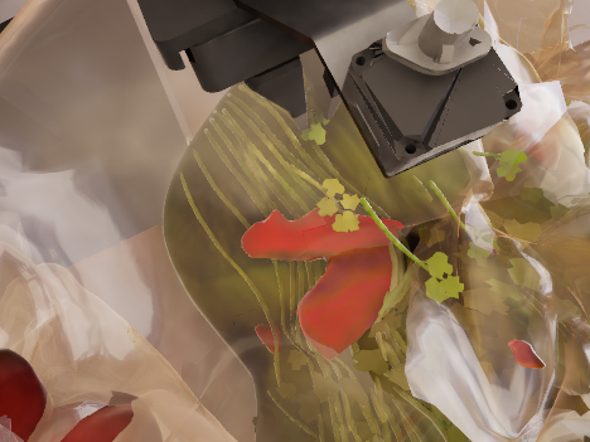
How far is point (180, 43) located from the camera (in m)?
0.142

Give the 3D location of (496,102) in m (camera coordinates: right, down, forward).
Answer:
(0.037, -0.024, 0.104)

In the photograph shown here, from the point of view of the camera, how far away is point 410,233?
0.234 m

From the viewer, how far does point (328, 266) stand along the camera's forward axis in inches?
9.42

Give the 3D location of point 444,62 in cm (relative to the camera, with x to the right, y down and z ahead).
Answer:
(2.7, -3.0, 9.7)

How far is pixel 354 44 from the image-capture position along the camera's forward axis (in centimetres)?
12.5

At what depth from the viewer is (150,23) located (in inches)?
5.71

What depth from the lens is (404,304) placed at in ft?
0.742

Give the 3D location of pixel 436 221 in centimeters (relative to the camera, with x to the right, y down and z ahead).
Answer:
(5.6, -0.3, 22.8)

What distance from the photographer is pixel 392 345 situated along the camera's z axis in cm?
23.3

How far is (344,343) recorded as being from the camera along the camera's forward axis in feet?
0.789

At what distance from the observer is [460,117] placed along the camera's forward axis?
10.3 cm
